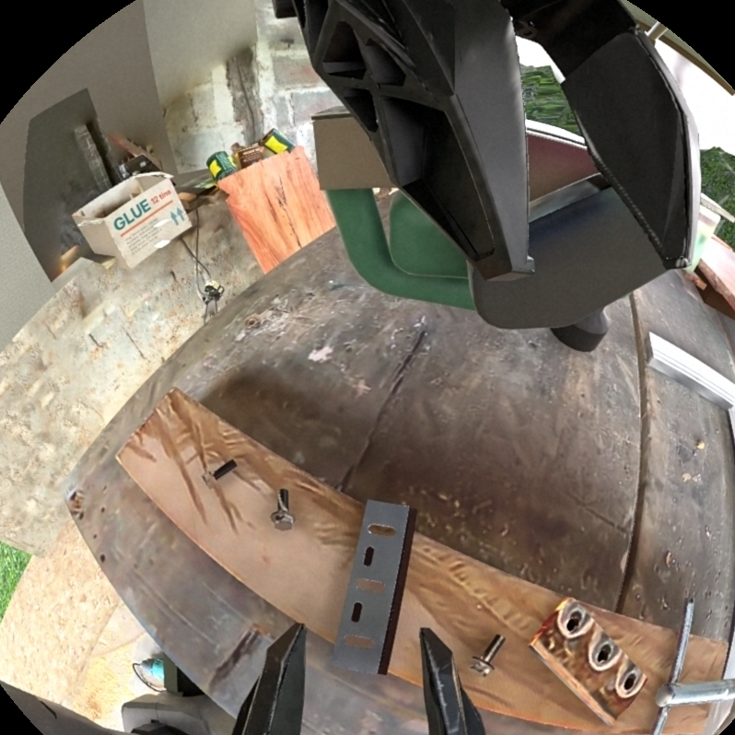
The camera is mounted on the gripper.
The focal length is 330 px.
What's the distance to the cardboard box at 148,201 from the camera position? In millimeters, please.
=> It's about 736 millimeters away.
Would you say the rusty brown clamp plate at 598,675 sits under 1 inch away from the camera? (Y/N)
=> N.
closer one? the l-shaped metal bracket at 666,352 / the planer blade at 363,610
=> Pretty sure it's the planer blade.
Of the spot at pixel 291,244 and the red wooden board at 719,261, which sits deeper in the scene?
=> The spot at pixel 291,244.
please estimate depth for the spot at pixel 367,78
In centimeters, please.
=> About 3.1 centimeters from the camera.
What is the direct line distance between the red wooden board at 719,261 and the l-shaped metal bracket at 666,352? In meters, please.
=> Roughly 0.349 meters in a straight line.
